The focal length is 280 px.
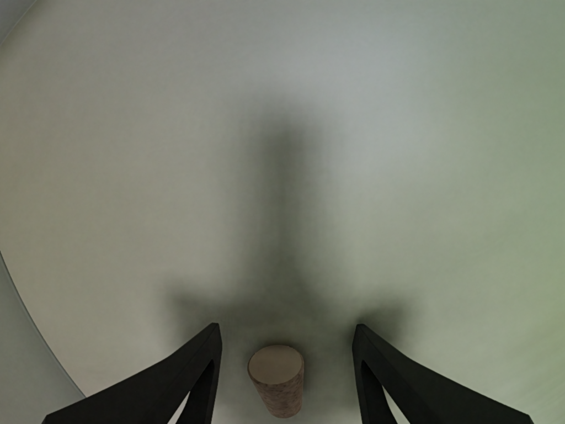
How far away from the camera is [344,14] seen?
7.4 centimetres

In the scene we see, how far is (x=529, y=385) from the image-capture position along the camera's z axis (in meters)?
0.102

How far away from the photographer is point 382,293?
0.097 m

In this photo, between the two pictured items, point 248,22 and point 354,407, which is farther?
point 354,407

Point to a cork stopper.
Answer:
(274,376)

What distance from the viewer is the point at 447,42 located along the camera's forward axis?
71 mm

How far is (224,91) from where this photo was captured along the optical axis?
8.6 centimetres

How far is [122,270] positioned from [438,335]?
14.4 centimetres

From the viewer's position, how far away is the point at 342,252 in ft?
0.310

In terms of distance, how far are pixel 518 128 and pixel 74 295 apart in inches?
8.90

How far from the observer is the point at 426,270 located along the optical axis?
0.092 meters

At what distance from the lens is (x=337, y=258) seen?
9.5 cm

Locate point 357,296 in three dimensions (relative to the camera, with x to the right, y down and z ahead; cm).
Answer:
(2.8, 3.2, 9.8)

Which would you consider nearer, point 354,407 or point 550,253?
point 550,253

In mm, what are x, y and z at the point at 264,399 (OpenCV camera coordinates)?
(-7, 78, 97)

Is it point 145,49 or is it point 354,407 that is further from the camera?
point 354,407

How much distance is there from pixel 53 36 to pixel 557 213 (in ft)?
0.829

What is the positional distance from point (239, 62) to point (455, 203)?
0.089 meters
